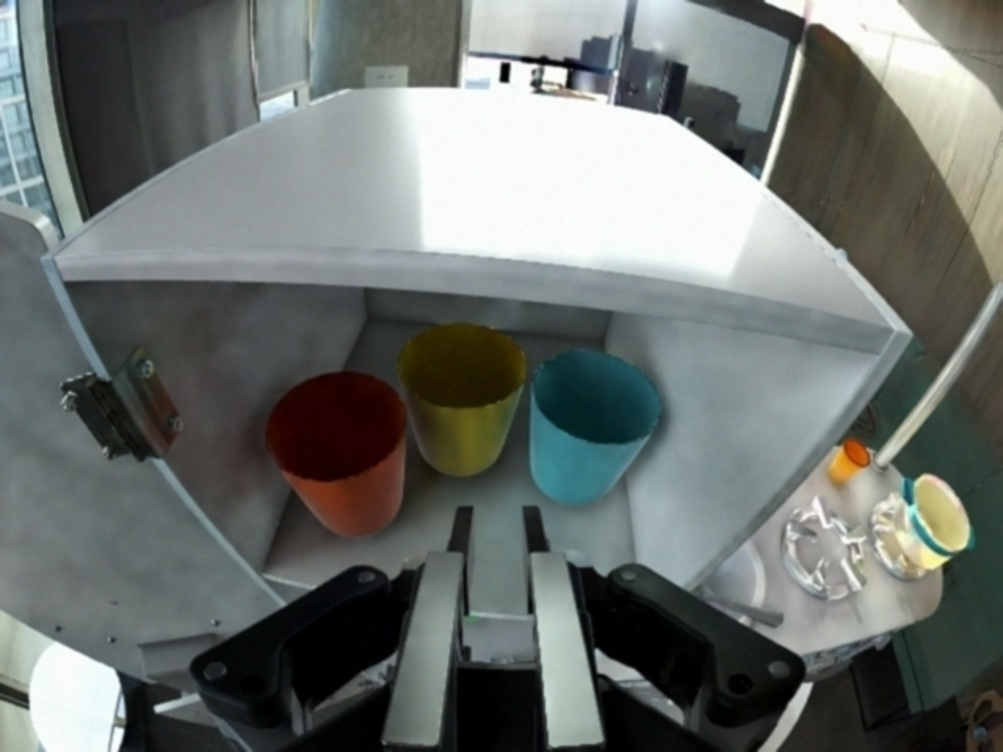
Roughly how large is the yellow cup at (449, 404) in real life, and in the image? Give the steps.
Actual size ≈ 9.8 cm
Edges: (430, 463), (476, 324)
Apparent size = √((476 - 430)² + (463 - 324)²) = 146 px
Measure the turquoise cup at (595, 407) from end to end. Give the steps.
Actual size ≈ 9.8 cm
Edges: (595, 350), (595, 500)
Apparent size = 500 - 350 = 150 px
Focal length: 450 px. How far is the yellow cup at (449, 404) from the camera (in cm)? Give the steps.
Distance from the camera = focal length · actual size / apparent size = 450 · 9.8 / 146 = 30.2 cm
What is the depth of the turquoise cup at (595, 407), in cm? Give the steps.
Distance from the camera = focal length · actual size / apparent size = 450 · 9.8 / 150 = 29.4 cm
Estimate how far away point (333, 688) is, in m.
0.090
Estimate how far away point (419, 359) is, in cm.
29.3
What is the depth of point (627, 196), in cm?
12.0
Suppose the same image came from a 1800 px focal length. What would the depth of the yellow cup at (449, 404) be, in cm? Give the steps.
Distance from the camera = focal length · actual size / apparent size = 1800 · 9.8 / 146 = 120.8 cm
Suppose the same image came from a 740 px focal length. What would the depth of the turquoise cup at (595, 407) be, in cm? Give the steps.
Distance from the camera = focal length · actual size / apparent size = 740 · 9.8 / 150 = 48.3 cm
